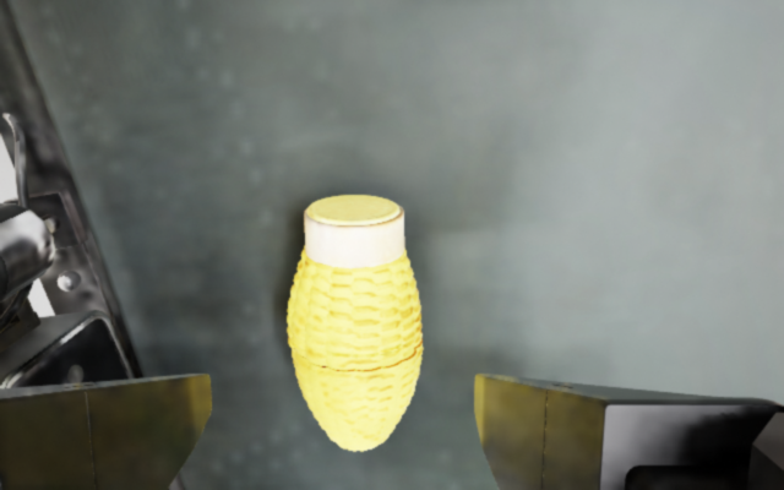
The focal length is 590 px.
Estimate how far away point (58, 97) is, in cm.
17.2
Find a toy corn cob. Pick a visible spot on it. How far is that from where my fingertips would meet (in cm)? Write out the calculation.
Where the fingertips would meet: pixel (343, 388), depth ≈ 15.3 cm
Toy corn cob: pixel (352, 322), depth ≈ 15.1 cm
Forward = object depth - fingertip depth = 15.1 - 15.3 = -0.2 cm
Right of the fingertips ≈ 0.3 cm
Down from the fingertips ≈ -1.7 cm
Distance = √(forward² + right² + down²) = √((-0.2)² + 0.3² + (-1.7)²) = 1.7 cm
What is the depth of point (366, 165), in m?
0.174
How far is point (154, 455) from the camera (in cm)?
12.2
